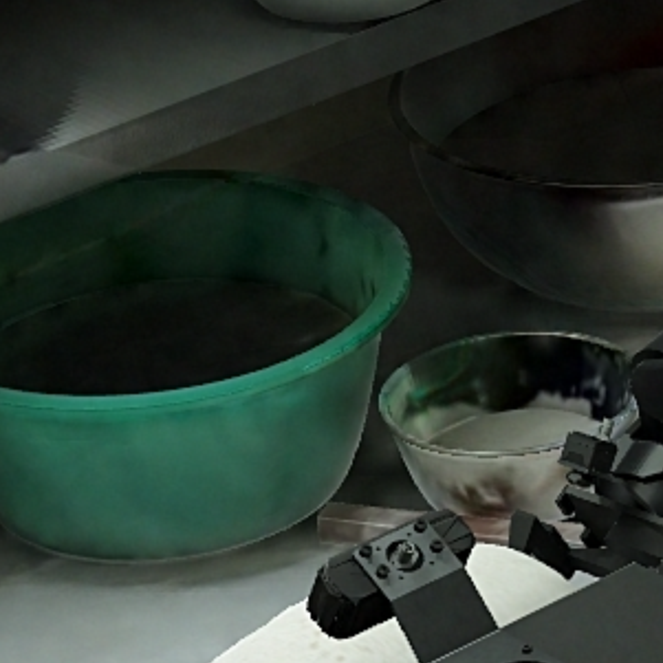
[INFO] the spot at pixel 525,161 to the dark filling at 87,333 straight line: 0.41 metres
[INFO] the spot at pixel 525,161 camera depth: 3.72 metres
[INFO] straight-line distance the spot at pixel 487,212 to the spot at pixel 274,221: 0.16 metres
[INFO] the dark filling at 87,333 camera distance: 3.51 metres
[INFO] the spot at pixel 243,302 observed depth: 3.53 metres
